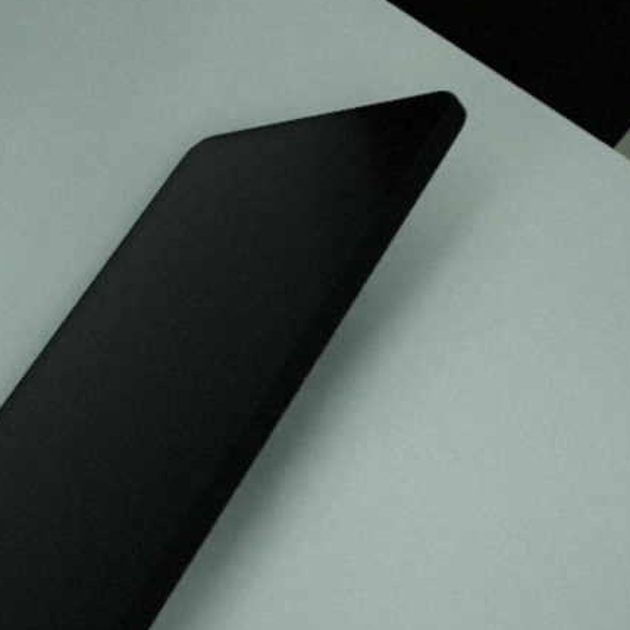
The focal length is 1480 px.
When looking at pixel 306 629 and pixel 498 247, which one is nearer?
pixel 306 629

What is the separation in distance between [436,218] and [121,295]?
137 mm

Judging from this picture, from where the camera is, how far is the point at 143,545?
0.414 meters

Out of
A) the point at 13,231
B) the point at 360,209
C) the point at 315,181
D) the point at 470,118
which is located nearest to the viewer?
the point at 360,209

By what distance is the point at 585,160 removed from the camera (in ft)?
2.017

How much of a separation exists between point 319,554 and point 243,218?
0.123 m

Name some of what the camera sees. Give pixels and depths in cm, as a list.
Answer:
- black tablet (156,466): 43.9 cm

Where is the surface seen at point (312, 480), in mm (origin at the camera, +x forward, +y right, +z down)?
(542, -1, 61)

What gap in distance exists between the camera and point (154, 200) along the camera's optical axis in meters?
0.581

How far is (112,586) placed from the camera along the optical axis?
409 millimetres

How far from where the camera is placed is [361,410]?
55.6 centimetres

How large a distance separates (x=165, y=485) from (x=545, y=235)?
0.231 metres

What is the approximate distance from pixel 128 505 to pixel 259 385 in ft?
0.171

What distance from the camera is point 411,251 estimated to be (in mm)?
589

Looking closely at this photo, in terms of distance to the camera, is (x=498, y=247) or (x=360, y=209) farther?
(x=498, y=247)

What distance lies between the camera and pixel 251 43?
63.0cm

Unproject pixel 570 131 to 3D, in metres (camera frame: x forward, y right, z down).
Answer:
(0.621, 0.107, -0.077)

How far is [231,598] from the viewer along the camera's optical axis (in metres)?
0.519
